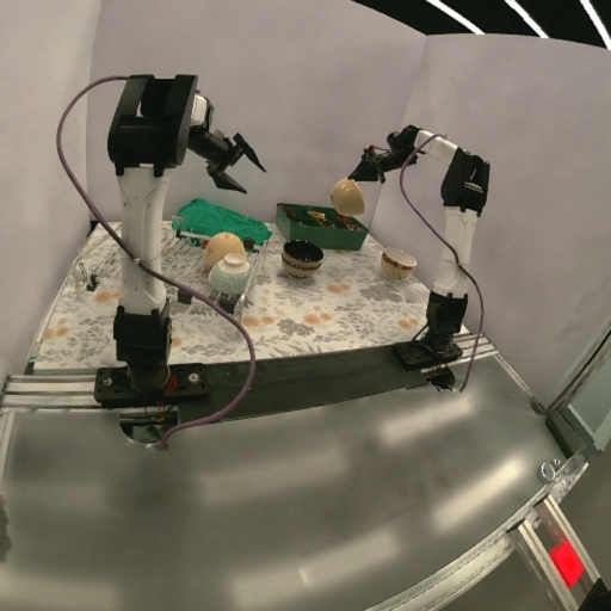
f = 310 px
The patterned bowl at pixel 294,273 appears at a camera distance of 81.8 centimeters.
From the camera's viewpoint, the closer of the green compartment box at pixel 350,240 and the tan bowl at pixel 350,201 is the tan bowl.
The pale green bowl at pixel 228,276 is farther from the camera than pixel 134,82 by 38.4 centimeters.
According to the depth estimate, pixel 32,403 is 36.8 centimeters from the camera.
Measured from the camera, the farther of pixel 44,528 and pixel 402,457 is pixel 402,457.
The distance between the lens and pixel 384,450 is 47.8 centimeters.
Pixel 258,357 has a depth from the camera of 59.3 centimeters.
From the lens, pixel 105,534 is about 26.3 centimeters away.
